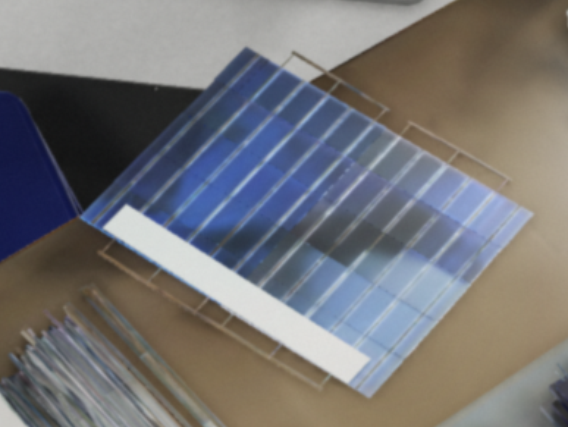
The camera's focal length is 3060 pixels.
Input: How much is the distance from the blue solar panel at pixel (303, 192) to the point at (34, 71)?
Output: 0.70 m
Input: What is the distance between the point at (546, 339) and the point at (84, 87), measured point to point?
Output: 0.82 m
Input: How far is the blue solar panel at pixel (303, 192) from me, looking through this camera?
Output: 1.83 m
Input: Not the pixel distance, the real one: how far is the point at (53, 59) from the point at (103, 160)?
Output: 0.12 m
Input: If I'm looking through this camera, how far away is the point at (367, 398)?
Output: 1.74 m
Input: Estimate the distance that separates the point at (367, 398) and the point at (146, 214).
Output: 0.19 m
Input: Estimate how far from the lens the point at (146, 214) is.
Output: 1.82 m
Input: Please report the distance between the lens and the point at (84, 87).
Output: 2.49 m
